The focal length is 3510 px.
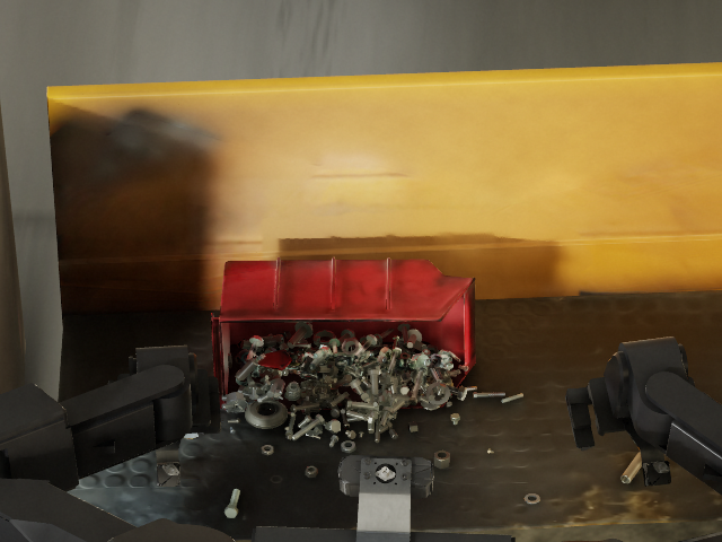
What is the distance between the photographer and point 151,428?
3790 mm

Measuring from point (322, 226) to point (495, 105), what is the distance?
0.869ft

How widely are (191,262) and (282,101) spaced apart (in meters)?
0.252

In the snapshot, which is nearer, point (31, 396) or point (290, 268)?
point (31, 396)

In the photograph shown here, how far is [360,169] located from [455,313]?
0.674ft

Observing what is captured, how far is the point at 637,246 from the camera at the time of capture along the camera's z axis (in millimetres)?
4245

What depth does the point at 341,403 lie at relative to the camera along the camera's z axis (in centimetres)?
410.4

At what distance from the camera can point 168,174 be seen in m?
4.150

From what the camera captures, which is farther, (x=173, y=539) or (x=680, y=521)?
(x=680, y=521)

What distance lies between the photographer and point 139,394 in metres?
3.776

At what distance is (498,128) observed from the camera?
162.87 inches

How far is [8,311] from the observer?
13.775ft

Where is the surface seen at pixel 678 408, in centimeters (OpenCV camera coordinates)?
(33.6, 14.5, 370.2)

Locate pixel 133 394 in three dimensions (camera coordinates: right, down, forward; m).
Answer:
(-0.245, 0.133, 3.777)

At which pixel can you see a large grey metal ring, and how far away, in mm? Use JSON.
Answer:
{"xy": [274, 405], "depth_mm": 4087}

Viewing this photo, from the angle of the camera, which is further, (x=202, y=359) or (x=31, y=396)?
(x=202, y=359)

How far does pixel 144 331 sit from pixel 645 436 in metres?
0.752

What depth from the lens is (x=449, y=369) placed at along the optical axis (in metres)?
4.145
